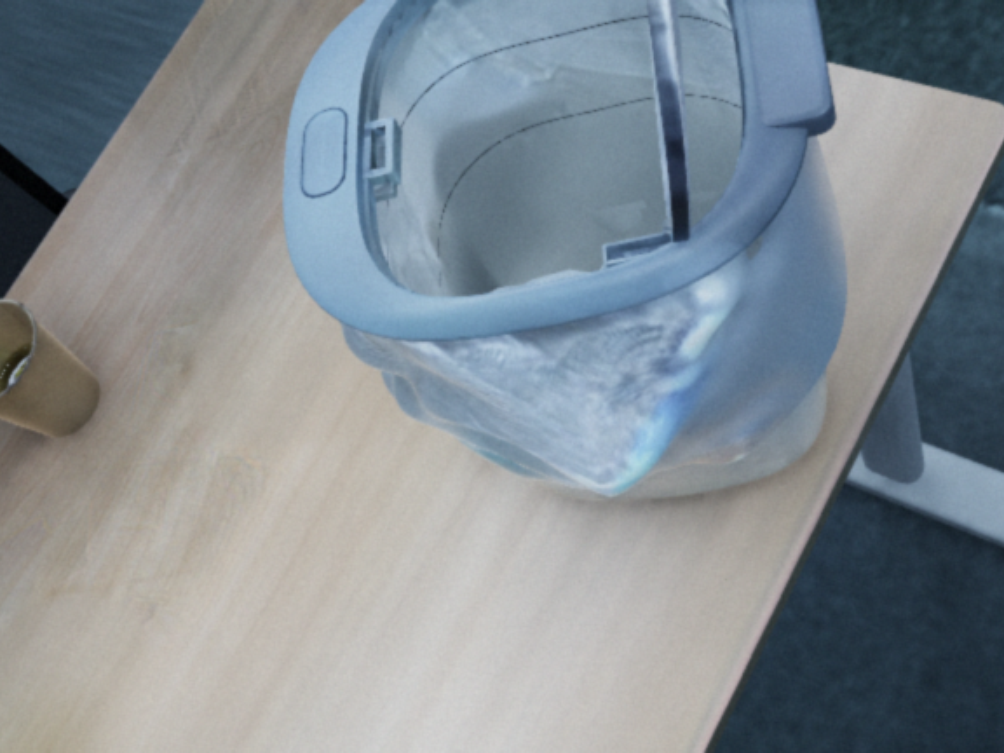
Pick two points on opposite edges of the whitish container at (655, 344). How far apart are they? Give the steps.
Physical span ≈ 18.8 cm
Edges: (441, 430), (846, 269)
Span in the image = √((846 - 441)² + (430 - 269)²) = 436 px
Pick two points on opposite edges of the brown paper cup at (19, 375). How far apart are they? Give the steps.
Physical span ≈ 6.9 cm
Edges: (5, 420), (37, 320)
Span in the image = √((37 - 5)² + (420 - 320)²) = 105 px
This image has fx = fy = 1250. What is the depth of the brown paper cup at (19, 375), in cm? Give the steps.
Depth = focal length × physical span / span in the image = 1250 × 6.9 / 105 = 82.1 cm
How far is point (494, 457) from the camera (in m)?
0.570
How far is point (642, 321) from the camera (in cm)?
45.3
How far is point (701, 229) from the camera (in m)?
0.440
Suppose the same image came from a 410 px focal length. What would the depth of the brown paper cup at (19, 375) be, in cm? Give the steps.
Depth = focal length × physical span / span in the image = 410 × 6.9 / 105 = 26.9 cm
